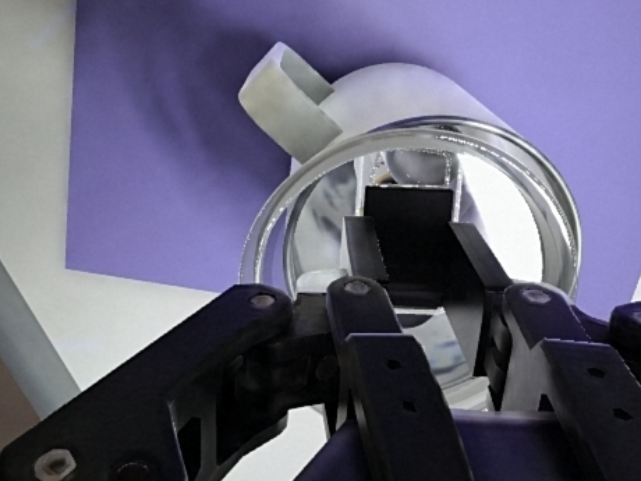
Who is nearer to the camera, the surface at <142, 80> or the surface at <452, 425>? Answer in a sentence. From the camera's viewpoint, the closer of the surface at <142, 80> and the surface at <452, 425> is the surface at <452, 425>.
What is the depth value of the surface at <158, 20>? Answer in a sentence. Looking through the camera, the surface at <158, 20> is about 0.250 m away.
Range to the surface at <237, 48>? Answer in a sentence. The distance from the camera to the surface at <237, 48> is 0.255 m.
